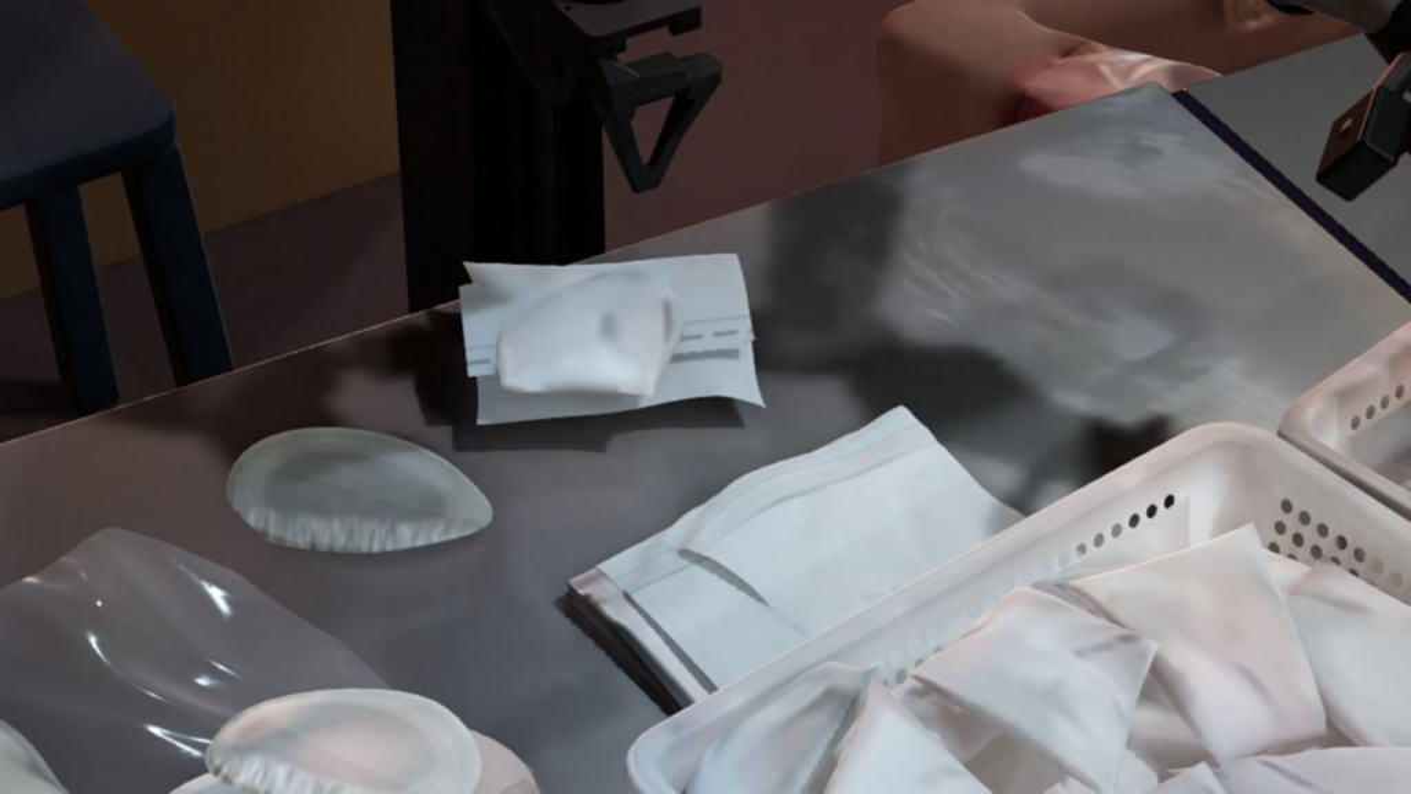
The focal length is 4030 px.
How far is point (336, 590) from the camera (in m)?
2.057
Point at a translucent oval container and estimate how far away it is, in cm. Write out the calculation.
Position in the image: (335, 477)
Edges: (227, 490), (479, 490)
Apparent span = 479 - 227 = 252 px
True span ≈ 13.2 cm
Depth = focal length * true span / apparent span = 4030 * 13.2 / 252 = 211.1 cm
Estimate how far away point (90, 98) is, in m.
2.981
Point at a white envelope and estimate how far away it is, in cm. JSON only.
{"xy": [717, 359], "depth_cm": 216.9}
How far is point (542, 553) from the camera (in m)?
2.080
